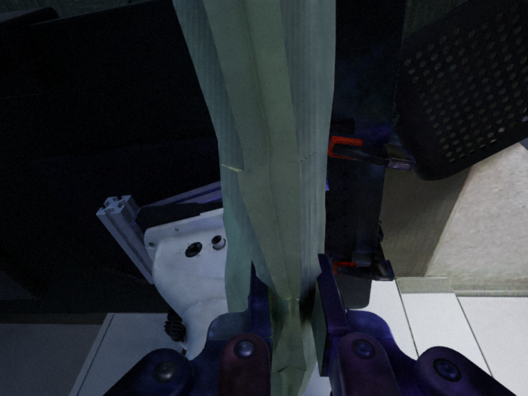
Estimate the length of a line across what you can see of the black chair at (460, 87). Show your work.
Physical size: about 37.0 cm
Edges: (460, 4), (460, 171)
Size in pixels = 171 - 4 = 167 px
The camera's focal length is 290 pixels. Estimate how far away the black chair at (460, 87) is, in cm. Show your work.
Depth = focal length * physical size / size in pixels = 290 * 37.0 / 167 = 64.3 cm
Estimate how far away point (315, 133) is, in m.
0.065
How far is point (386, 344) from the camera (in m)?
0.081
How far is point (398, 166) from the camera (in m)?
0.343
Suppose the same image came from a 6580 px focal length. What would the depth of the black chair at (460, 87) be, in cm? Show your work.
Depth = focal length * physical size / size in pixels = 6580 * 37.0 / 167 = 1457.8 cm
